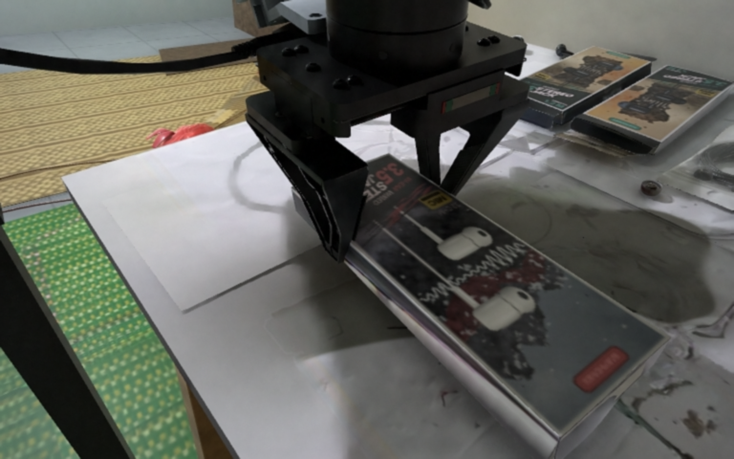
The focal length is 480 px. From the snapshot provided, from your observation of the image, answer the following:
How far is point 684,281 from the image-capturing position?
0.276m

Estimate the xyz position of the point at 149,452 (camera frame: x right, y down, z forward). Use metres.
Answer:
(-0.397, 0.407, 0.868)

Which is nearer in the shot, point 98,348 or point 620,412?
point 620,412

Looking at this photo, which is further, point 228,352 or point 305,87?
point 228,352

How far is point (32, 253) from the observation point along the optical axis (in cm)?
129.8

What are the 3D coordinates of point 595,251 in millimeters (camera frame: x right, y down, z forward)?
(143, 14, 297)

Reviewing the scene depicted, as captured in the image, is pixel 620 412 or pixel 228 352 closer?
pixel 620 412

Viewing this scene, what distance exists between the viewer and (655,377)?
0.224 meters

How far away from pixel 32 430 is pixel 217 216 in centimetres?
85.8

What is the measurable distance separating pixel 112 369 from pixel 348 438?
0.991m

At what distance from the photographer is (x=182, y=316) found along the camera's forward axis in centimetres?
25.3

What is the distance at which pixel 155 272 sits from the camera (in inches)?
11.00

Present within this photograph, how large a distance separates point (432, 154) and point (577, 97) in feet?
0.847

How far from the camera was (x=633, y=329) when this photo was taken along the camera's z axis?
188 millimetres

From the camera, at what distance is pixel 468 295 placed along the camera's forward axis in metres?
0.204

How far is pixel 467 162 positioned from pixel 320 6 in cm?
10.2

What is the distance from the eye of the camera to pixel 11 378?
97.7cm

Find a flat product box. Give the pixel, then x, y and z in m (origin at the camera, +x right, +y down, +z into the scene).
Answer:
(525,329), at (0.063, 0.040, 0.189)
